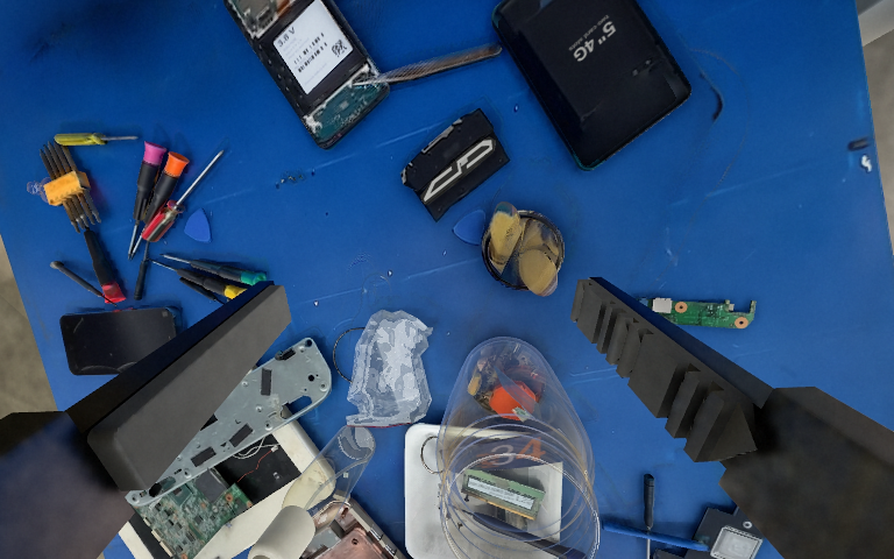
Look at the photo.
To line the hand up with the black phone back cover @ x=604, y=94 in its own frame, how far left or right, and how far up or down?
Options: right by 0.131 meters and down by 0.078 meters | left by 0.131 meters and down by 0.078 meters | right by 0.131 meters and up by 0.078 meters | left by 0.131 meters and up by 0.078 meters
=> right by 0.131 meters and up by 0.078 meters
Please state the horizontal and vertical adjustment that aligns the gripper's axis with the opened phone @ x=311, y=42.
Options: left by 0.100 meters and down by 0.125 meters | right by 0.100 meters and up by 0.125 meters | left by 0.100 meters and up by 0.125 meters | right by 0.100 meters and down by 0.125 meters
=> left by 0.100 meters and up by 0.125 meters
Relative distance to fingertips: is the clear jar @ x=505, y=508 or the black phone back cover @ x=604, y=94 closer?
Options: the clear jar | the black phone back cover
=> the clear jar
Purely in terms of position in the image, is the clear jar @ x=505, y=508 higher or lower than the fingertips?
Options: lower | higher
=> lower
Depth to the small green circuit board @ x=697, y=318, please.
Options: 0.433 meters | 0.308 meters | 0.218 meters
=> 0.218 meters
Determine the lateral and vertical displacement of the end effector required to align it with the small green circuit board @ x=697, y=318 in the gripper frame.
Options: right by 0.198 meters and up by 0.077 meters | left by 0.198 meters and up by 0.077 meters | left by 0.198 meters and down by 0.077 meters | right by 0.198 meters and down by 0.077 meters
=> right by 0.198 meters and down by 0.077 meters
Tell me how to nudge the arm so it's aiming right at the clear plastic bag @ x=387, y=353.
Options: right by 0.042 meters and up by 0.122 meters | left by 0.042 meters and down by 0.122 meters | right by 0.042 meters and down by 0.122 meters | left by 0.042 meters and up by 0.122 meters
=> left by 0.042 meters and down by 0.122 meters
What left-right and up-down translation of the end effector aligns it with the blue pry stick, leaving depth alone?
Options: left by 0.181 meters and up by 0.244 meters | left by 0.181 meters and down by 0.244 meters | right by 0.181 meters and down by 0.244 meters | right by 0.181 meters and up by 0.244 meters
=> right by 0.181 meters and down by 0.244 meters
